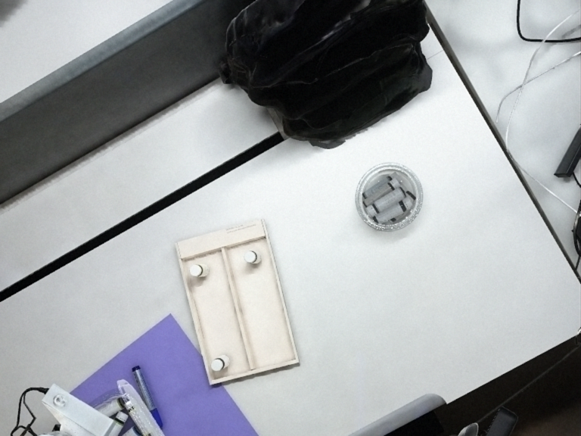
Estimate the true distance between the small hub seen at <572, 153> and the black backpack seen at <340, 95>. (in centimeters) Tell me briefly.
About 45 cm, straight-line.
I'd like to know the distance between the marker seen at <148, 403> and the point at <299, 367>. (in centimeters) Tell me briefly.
approx 30 cm
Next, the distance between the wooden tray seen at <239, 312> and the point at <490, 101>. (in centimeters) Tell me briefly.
approx 63 cm
